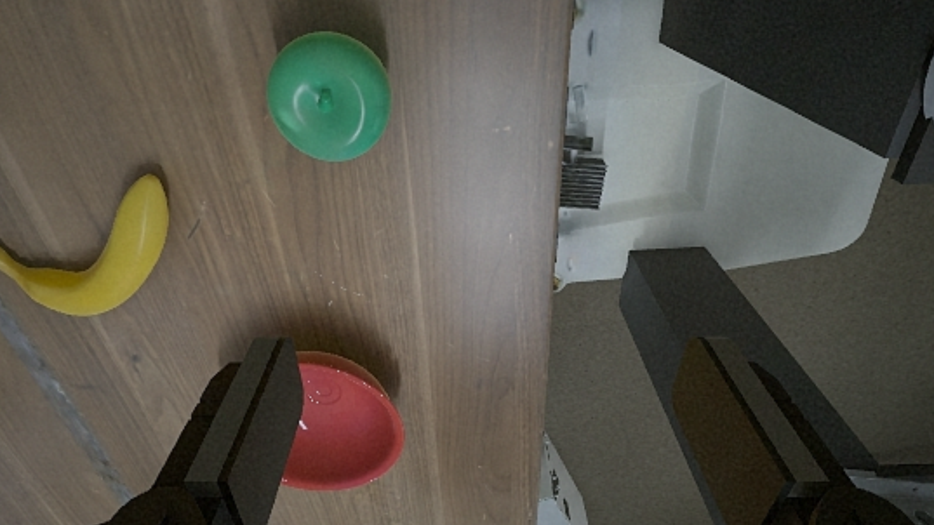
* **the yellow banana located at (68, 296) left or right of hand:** left
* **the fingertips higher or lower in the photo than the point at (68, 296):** lower
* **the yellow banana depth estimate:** 39.6cm
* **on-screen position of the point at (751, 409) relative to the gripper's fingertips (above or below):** below
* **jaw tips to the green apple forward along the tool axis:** 19.5cm
